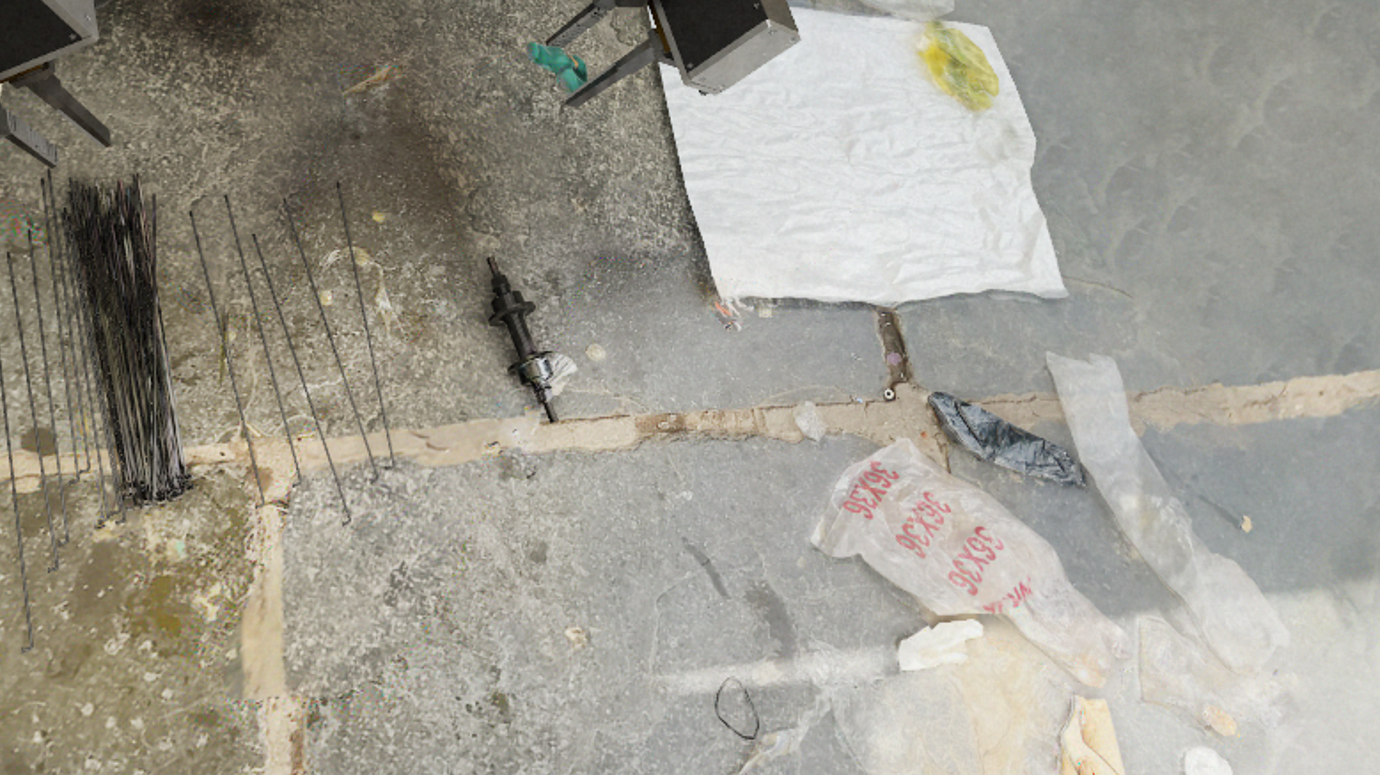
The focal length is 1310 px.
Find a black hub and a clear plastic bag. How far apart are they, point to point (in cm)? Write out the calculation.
Black hub: pixel (522, 339), depth ≈ 109.6 cm
Clear plastic bag: pixel (1210, 598), depth ≈ 117.0 cm
Gap across the image ≈ 65.3 cm
Depth gap = 117.0 − 109.6 = 7.4 cm
Distance = √(gap across the image² + depth gap²) = √(65.3² + 7.4²) = 65.7 cm
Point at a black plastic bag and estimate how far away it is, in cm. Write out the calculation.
Location: (965, 419)
Edges: (931, 408), (1087, 484)
Apparent size = √((1087 − 931)² + (484 − 408)²) = 174 px
True size ≈ 16.3 cm
Distance from the camera = focal length × true size / apparent size = 1310 × 16.3 / 174 = 122.7 cm
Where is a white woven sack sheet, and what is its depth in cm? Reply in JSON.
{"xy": [868, 172], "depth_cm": 127.7}
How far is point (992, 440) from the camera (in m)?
1.202
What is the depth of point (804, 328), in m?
1.203
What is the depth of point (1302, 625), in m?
1.219
